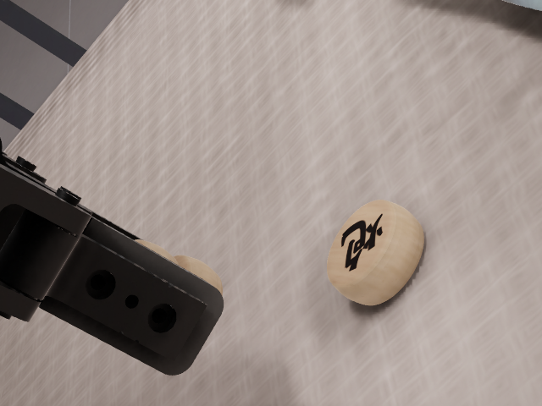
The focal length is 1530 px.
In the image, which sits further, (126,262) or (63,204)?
(126,262)

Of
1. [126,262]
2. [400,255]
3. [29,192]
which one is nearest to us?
[29,192]

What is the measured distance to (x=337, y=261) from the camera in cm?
35.5

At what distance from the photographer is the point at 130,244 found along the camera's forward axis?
0.326 m

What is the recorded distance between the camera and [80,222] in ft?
0.968

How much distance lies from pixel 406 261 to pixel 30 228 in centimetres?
9.2

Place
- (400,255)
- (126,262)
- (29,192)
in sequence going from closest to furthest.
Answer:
(29,192) → (126,262) → (400,255)

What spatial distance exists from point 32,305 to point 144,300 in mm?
33

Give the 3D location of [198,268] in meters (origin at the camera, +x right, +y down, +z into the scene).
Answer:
(-0.016, 0.015, 0.347)

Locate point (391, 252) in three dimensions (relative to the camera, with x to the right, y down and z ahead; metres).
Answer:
(0.027, 0.011, 0.342)

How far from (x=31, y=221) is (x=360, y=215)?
9.3 cm

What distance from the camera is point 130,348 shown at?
1.085 ft

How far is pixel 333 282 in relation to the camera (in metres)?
0.352

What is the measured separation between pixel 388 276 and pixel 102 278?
0.065 m

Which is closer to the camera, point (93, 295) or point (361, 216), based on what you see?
point (93, 295)

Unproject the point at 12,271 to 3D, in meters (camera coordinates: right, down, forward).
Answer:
(-0.050, 0.013, 0.292)

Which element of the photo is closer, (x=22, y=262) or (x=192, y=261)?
(x=22, y=262)

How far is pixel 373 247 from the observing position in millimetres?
345

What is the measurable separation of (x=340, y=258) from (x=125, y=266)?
0.191 ft

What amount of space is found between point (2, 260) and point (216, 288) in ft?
0.191

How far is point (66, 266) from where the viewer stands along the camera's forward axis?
31.1cm

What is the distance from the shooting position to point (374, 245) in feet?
1.131

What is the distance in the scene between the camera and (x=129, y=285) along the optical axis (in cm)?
32.0
